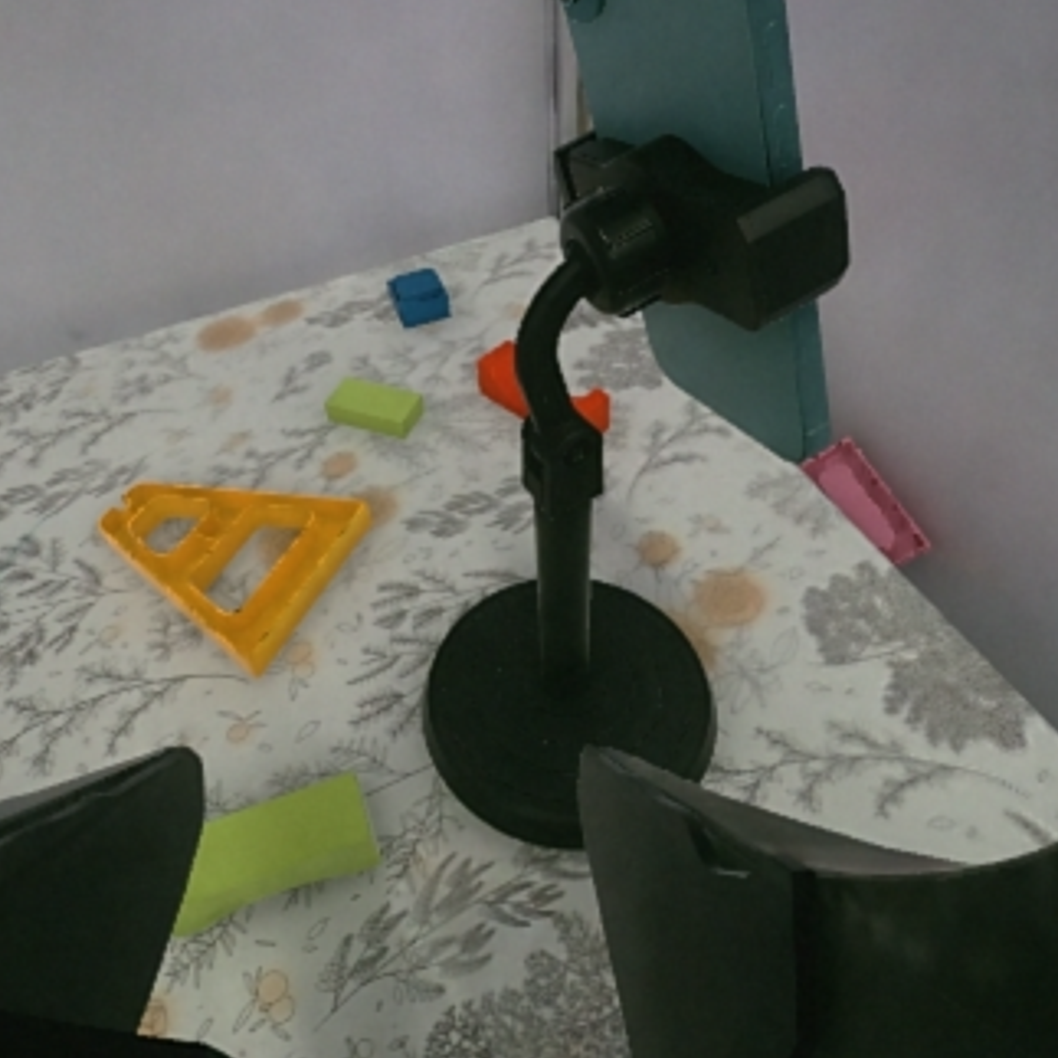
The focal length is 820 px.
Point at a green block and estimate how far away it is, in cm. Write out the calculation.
Location: (325, 827)
Endpoints: (249, 809), (279, 890)
Apparent size = √((279 − 249)² + (890 − 809)²) = 86 px
Real size ≈ 2.9 cm
Distance = focal length × real size ÷ apparent size = 820 × 2.9 ÷ 86 = 27.7 cm
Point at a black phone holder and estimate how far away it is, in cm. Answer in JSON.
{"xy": [535, 660], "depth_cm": 32.1}
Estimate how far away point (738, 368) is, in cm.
20.6
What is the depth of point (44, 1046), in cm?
1.5
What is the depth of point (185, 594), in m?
0.390
